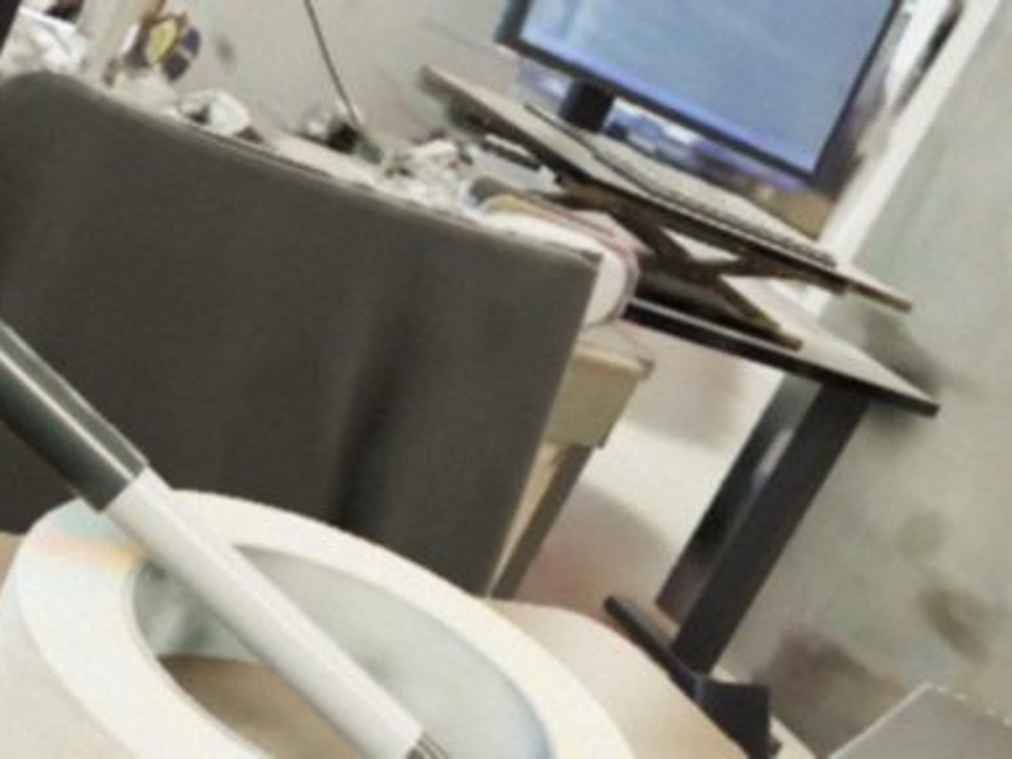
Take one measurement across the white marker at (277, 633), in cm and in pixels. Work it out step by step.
Actual size ≈ 1.0 cm
Edge pixels: (255, 658), (299, 611)
Size in pixels = √((299 - 255)² + (658 - 611)²) = 64 px
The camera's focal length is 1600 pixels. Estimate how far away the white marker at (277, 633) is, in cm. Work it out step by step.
Depth = focal length × actual size / size in pixels = 1600 × 1.0 / 64 = 25.0 cm
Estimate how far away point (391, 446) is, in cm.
108.5
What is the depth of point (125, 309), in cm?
95.1
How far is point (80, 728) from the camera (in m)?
0.219
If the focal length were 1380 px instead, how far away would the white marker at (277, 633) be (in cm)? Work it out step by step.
Depth = focal length × actual size / size in pixels = 1380 × 1.0 / 64 = 21.6 cm
